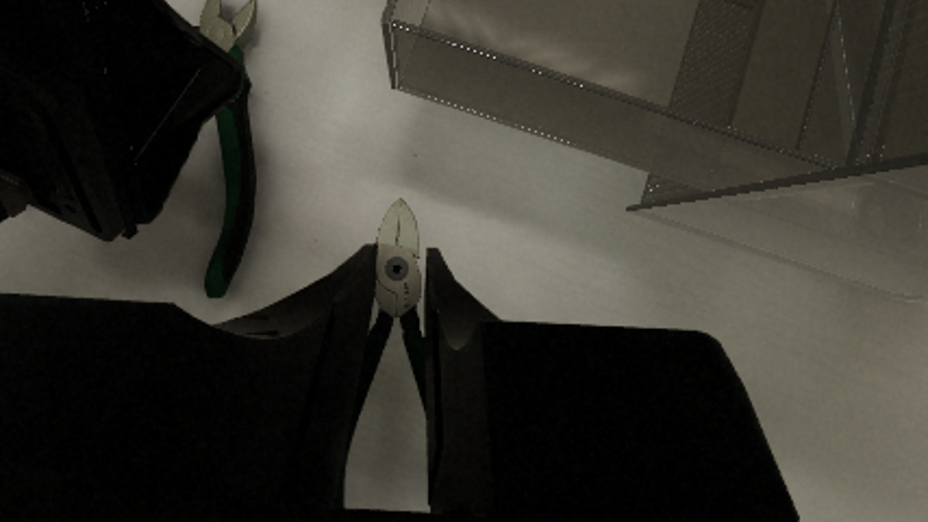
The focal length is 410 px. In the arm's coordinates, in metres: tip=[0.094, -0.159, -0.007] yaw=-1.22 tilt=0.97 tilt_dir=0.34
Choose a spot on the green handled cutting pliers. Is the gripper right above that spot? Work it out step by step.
Green handled cutting pliers: pixel (233, 140)
Where the gripper would land: (399, 241)
Error right in the picture ≈ -0.090 m
Error up in the picture ≈ 0.047 m
Picture right, in the arm's axes = (cos(yaw), sin(yaw)) = (cos(-1.22), sin(-1.22)) = (0.344, -0.939)
Picture up, in the arm's axes = (-sin(yaw), cos(yaw)) = (0.939, 0.344)
Move = error right × picture right + error up × picture up = -0.090 × (0.344, -0.939) + 0.047 × (0.939, 0.344) = (0.013, 0.101) m
Goal = tip + move = (0.094, -0.159) + (0.013, 0.101) = (0.107, -0.058) m
Length of the move = √(0.013² + 0.101²) = 0.102 m
Lined up (within 0.02 m)? 0.102 ≥ 0.02, so no
